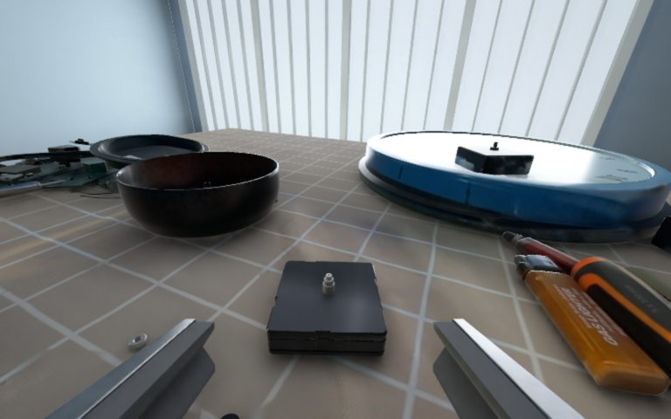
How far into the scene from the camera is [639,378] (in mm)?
111

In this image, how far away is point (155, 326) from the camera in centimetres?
14.1

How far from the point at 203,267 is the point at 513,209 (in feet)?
0.840

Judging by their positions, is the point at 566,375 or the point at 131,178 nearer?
the point at 566,375

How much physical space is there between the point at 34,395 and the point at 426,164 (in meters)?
0.297

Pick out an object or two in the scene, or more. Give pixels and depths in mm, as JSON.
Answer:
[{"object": "orange lighter", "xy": [623, 370], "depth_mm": 112}, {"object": "black square clock movement", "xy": [324, 296], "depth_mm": 142}, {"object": "round black casing", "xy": [190, 209], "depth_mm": 196}, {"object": "green circuit board", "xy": [93, 175], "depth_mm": 349}]

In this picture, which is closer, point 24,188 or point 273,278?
point 273,278

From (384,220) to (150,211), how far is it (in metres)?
0.196

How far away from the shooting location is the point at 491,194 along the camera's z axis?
0.237m

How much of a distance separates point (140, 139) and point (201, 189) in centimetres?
28.2

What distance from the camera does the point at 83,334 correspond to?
0.135 meters

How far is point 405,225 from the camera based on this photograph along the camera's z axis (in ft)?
0.836

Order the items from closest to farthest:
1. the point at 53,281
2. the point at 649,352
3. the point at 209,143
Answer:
the point at 649,352
the point at 53,281
the point at 209,143

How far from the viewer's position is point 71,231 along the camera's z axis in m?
0.228

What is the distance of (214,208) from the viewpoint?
0.202 meters

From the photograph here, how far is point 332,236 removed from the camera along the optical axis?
9.18 inches

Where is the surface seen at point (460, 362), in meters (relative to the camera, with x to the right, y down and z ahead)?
(0.037, 0.046, 0.080)

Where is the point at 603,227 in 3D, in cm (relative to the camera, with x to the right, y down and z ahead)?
(22.7, 1.5, 22.7)
